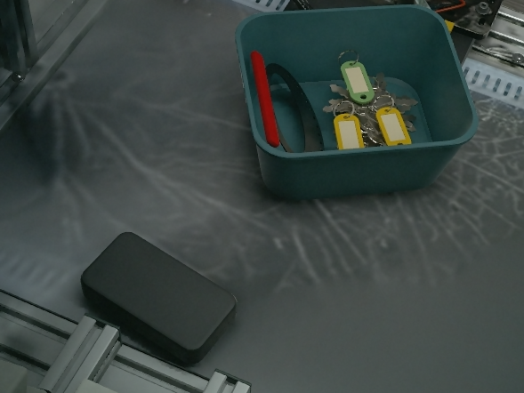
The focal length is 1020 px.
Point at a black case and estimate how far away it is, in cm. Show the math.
Location: (119, 284)
Opposite edges: (98, 256), (221, 336)
Span in the image = sqrt((221 - 98)^2 + (336 - 256)^2) = 147 px
Real span: about 11.8 cm
Depth = focal length * real span / span in the image = 1020 * 11.8 / 147 = 81.9 cm
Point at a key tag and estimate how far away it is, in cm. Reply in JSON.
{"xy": [363, 85], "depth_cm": 91.1}
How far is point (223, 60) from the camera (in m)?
0.980
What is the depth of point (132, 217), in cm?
86.6
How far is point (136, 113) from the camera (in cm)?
93.1
